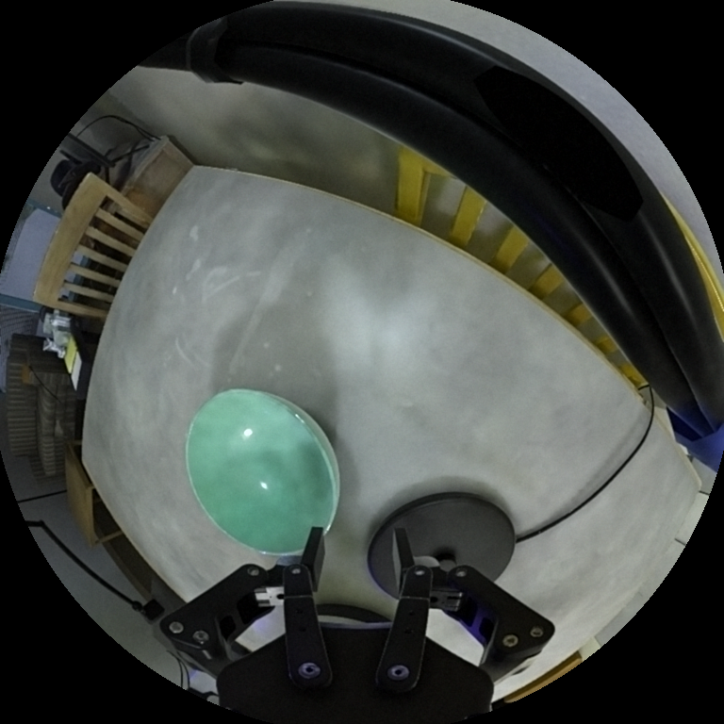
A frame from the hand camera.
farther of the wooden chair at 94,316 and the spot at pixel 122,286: wooden chair at 94,316
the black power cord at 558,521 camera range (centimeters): 19
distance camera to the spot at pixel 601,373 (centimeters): 20
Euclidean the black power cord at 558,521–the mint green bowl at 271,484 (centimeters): 32
